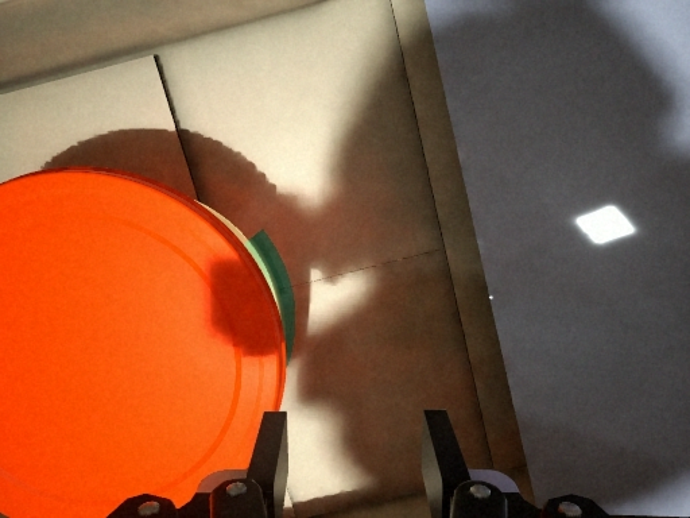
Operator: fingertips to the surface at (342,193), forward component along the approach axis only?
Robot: Roughly 13.3 cm ahead of the tips.
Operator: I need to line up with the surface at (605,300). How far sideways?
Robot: 10.9 cm to the right, roughly.
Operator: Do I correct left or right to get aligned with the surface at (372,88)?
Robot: Looks like right.
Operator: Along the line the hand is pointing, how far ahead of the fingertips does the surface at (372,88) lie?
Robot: That'd be 13.6 cm.
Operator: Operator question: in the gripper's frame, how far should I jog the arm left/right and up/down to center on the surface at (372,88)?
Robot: It's 1.1 cm to the right and 11.6 cm up.
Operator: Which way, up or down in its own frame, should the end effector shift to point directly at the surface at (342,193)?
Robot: In the tool frame, the vertical direction toward the surface at (342,193) is up.
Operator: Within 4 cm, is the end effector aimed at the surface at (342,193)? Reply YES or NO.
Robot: NO
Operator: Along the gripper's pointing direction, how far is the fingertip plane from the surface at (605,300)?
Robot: Close to 7.0 cm.
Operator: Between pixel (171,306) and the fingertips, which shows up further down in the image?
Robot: In the image, the fingertips appear further down.
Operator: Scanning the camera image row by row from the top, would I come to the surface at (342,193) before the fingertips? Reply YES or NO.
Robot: YES.
